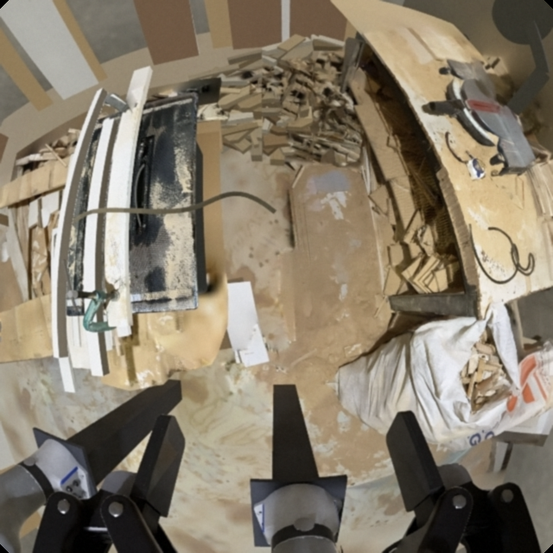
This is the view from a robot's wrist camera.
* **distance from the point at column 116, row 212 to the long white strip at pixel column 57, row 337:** 27.7 centimeters
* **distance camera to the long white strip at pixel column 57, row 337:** 38.5 centimeters
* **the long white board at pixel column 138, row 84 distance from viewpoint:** 48.7 centimeters
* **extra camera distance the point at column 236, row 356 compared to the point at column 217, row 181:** 23.7 centimeters
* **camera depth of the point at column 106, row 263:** 44.4 centimeters
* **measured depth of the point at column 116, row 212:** 45.3 centimeters
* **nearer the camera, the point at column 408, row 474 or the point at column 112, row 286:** The point at column 408, row 474
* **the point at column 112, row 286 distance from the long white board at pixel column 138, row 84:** 51.3 centimeters
